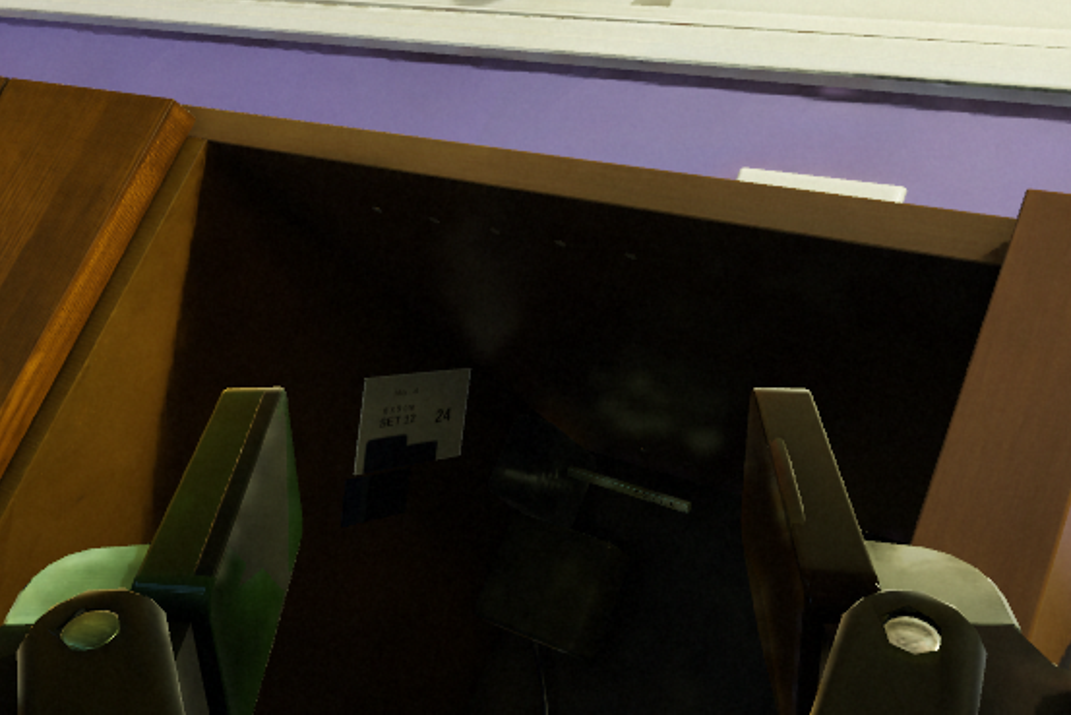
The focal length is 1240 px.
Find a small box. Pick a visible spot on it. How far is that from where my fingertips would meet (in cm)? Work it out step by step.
Where the fingertips would meet: at (520, 441), depth: about 15.0 cm
Small box: at (568, 570), depth: about 74.5 cm
Forward = object depth - fingertip depth = 74.5 - 15.0 = 59.5 cm
Right of the fingertips: about 0.6 cm
Down from the fingertips: about 13.3 cm
Straight-line distance = sqrt(forward^2 + right^2 + down^2) = sqrt(59.5^2 + 0.6^2 + 13.3^2) = 61.0 cm
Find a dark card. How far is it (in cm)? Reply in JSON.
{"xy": [380, 489], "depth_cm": 67.0}
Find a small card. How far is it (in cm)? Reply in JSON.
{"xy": [434, 402], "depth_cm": 69.5}
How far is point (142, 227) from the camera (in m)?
0.526
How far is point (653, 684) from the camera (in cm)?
73.2
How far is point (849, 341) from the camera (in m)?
0.448
